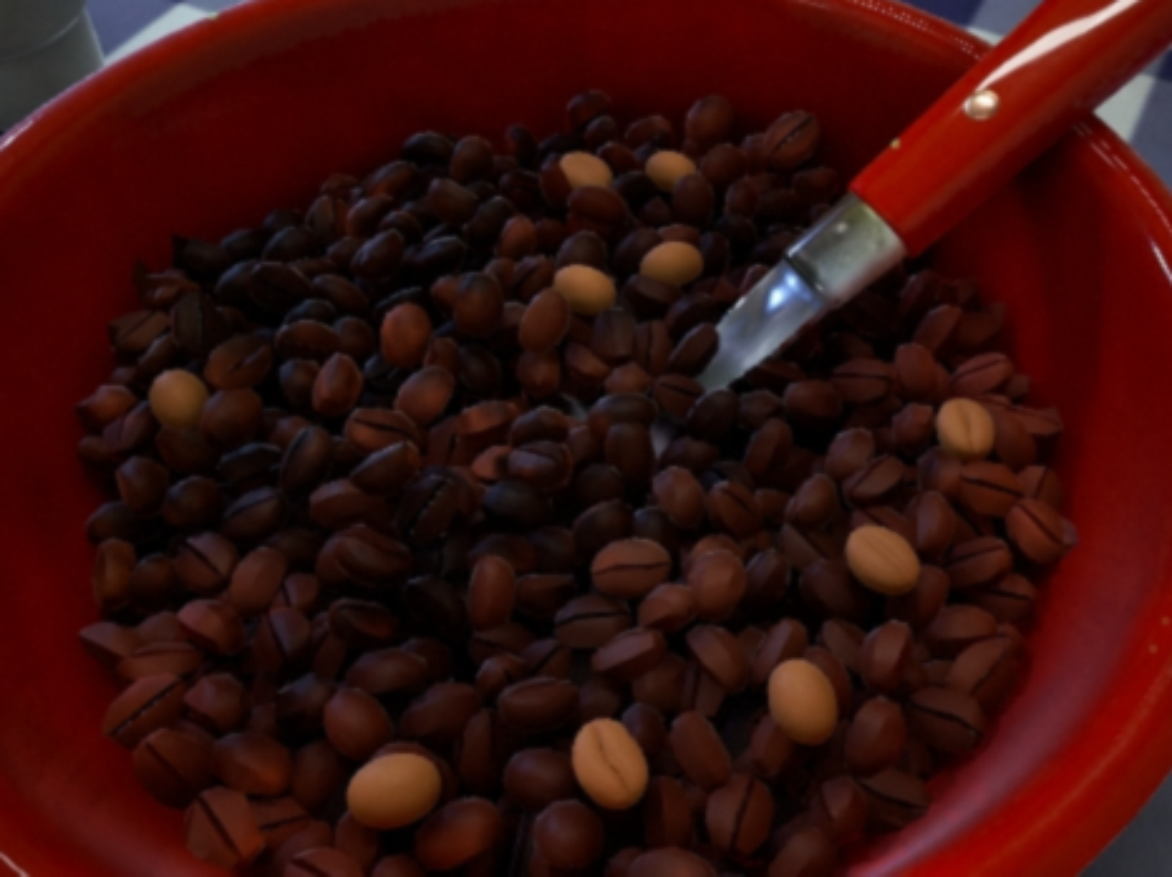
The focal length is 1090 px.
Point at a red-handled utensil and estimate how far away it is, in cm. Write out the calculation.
Location: (971, 162)
Endpoints: (927, 110), (993, 191)
Span in the image = √((993 - 927)² + (191 - 110)²) = 104 px
True span ≈ 1.5 cm
Depth = focal length · true span / span in the image = 1090 · 1.5 / 104 = 15.7 cm
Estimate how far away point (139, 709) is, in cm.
12.7
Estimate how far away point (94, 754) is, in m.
0.120
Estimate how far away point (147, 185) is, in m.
0.160
